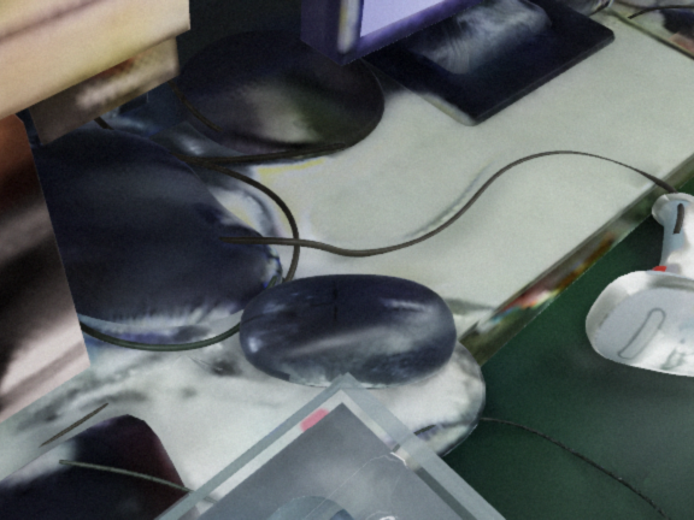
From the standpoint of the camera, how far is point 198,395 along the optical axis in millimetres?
357

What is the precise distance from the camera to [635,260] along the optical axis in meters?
0.483

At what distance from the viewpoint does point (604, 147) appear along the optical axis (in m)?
0.538

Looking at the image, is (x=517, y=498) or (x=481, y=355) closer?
(x=517, y=498)

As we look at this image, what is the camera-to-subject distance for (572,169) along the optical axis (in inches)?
20.32

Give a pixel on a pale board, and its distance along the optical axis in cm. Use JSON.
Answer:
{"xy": [422, 161], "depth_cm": 50.1}

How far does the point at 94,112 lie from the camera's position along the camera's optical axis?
1.150ft

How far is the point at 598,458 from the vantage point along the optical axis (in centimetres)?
38.0

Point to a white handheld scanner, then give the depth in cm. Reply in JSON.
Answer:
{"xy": [674, 329], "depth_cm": 38.5}

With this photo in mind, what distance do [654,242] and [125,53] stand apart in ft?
1.257

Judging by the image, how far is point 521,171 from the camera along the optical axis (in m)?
0.507

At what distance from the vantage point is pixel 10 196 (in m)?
0.258

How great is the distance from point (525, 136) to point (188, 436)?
0.339m

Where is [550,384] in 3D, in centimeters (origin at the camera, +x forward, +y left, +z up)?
(40.7, -11.7, -7.2)

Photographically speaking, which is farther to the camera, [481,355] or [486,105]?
[486,105]

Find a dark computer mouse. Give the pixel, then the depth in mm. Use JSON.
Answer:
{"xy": [382, 313], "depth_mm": 357}

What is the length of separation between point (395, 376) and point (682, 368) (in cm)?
17.3

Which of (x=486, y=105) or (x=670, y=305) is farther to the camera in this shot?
(x=486, y=105)

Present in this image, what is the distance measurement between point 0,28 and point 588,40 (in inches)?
20.99

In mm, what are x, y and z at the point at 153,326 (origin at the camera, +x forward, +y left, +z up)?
(381, 106, -36)
